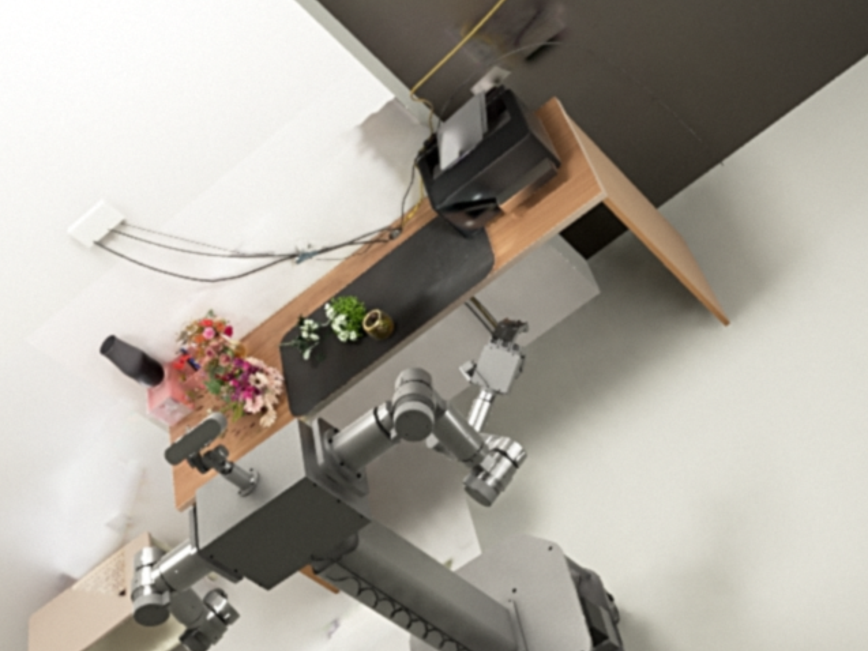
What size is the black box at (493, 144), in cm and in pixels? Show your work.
Physical size ≈ 38.5 cm
Edge pixels: (427, 194), (534, 114)
Size in pixels = √((534 − 427)² + (194 − 114)²) = 134 px
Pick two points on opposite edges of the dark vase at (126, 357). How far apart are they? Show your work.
Physical size ≈ 22.7 cm
Edge pixels: (102, 343), (163, 380)
Size in pixels = √((163 − 102)² + (380 − 343)²) = 71 px
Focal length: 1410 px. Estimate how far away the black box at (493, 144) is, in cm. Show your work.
Distance from the camera = focal length × physical size ÷ size in pixels = 1410 × 38.5 ÷ 134 = 405.1 cm
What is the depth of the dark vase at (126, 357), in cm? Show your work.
Distance from the camera = focal length × physical size ÷ size in pixels = 1410 × 22.7 ÷ 71 = 450.8 cm
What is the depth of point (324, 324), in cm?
423.7
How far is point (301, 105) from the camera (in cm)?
404.6
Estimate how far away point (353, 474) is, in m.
3.06
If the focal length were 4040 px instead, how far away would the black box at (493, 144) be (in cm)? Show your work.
Distance from the camera = focal length × physical size ÷ size in pixels = 4040 × 38.5 ÷ 134 = 1160.7 cm
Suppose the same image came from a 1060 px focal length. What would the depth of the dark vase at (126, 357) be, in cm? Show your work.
Distance from the camera = focal length × physical size ÷ size in pixels = 1060 × 22.7 ÷ 71 = 338.9 cm
